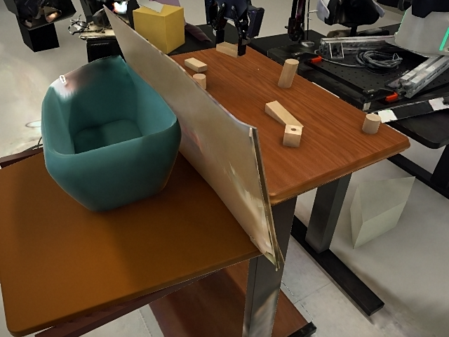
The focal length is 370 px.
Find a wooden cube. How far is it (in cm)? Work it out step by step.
Position in the image: (295, 139)
Edge pixels: (290, 146), (294, 125)
Apparent size = √((294 - 290)² + (146 - 125)²) = 21 px
Real size ≈ 3.9 cm
Distance = focal length × real size / apparent size = 370 × 3.9 / 21 = 68.7 cm
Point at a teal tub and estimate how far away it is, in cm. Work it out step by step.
Position in the image: (128, 161)
Edge pixels: (44, 154), (172, 111)
Apparent size = √((172 - 44)² + (154 - 111)²) = 135 px
Real size ≈ 23.9 cm
Distance = focal length × real size / apparent size = 370 × 23.9 / 135 = 65.5 cm
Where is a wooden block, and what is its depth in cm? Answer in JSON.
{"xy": [231, 49], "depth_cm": 81.2}
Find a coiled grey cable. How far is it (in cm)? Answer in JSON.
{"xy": [380, 66], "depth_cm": 99.9}
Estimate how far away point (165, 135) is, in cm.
64.9
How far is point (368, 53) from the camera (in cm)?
110.8
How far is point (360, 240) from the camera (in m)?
1.444
